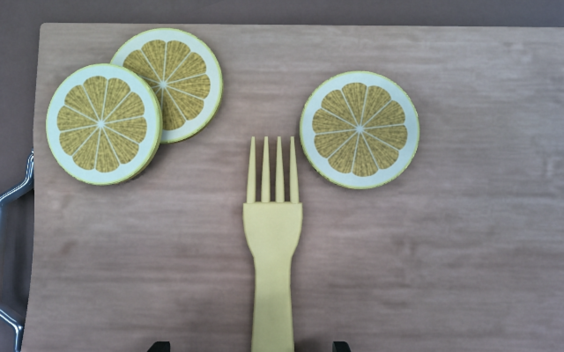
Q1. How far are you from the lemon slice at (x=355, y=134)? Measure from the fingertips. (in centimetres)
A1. 11.3

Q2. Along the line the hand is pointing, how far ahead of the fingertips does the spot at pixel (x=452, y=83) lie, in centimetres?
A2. 1.3

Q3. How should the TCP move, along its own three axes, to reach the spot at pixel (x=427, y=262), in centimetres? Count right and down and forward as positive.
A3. 8.3, -4.0, 0.9

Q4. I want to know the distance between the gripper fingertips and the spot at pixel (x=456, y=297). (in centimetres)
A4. 9.9

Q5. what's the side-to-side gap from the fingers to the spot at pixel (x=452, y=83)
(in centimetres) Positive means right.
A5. 9.8

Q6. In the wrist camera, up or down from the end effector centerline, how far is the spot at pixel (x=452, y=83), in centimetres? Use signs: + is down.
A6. -12.8

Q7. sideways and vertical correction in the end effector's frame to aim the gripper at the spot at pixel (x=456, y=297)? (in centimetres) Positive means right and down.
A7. 9.6, -2.3

